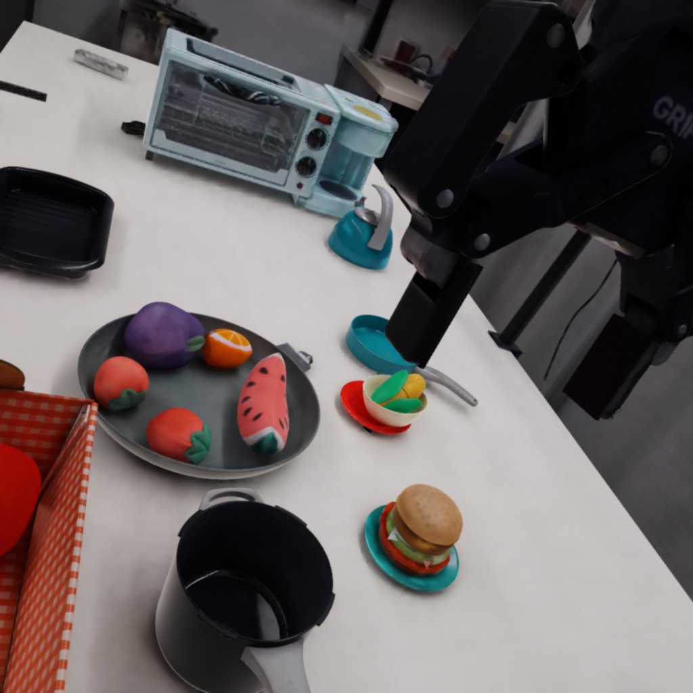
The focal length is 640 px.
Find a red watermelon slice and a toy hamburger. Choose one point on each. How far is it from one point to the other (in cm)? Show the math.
Red watermelon slice: pixel (258, 407), depth ≈ 63.2 cm
Toy hamburger: pixel (430, 521), depth ≈ 57.7 cm
Offset across the image ≈ 19.0 cm
Depth offset = 63.2 - 57.7 = 5.5 cm
Straight-line distance = sqrt(offset across the image^2 + depth offset^2) = sqrt(19.0^2 + 5.5^2) = 19.8 cm
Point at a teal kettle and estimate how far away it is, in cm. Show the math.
Pixel: (346, 233)
Opposite edges: (346, 261), (393, 210)
Size in the image = sqrt((393 - 346)^2 + (261 - 210)^2) = 69 px
Real size ≈ 12.0 cm
Depth = focal length * real size / size in the image = 640 * 12.0 / 69 = 111.3 cm
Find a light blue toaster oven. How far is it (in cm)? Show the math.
Pixel: (314, 149)
Opposite edges: (152, 91), (370, 170)
Size in the image = sqrt((370 - 152)^2 + (170 - 91)^2) = 232 px
Real size ≈ 46.4 cm
Depth = focal length * real size / size in the image = 640 * 46.4 / 232 = 128.0 cm
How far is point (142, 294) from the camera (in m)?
0.810
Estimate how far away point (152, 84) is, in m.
1.566
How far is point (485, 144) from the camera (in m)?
0.169
